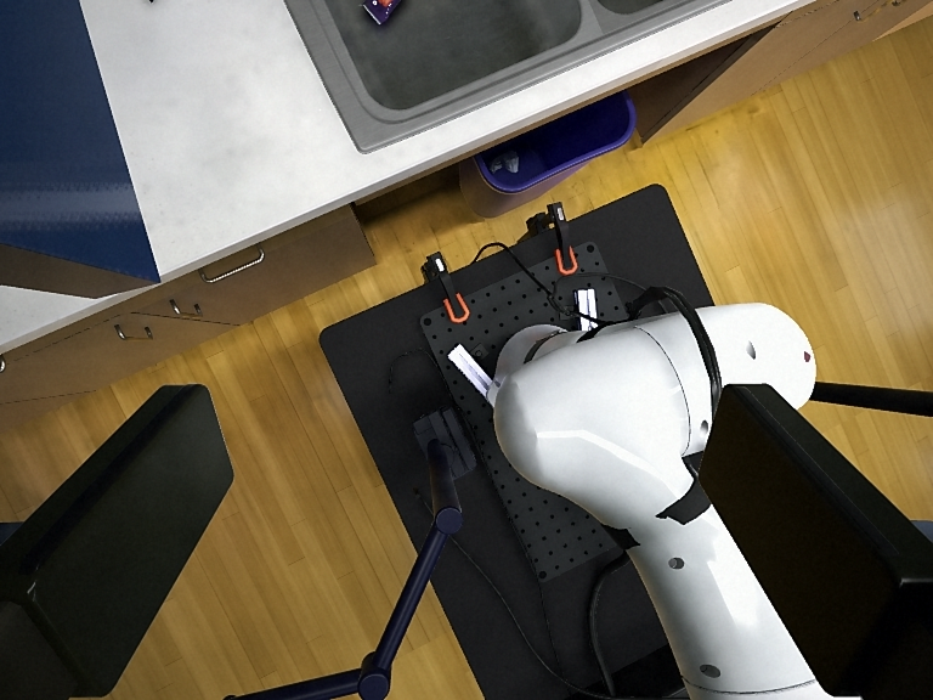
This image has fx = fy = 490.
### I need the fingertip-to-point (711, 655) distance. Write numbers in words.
Three hundred twenty-four millimetres.

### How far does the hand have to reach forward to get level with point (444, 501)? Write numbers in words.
Two hundred thirty-nine millimetres.

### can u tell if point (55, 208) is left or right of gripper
Left.

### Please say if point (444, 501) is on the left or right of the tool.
Left.

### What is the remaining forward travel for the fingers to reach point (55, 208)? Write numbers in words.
Twenty-four millimetres.

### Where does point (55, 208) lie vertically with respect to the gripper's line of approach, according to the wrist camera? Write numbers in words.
Up: thirty millimetres.

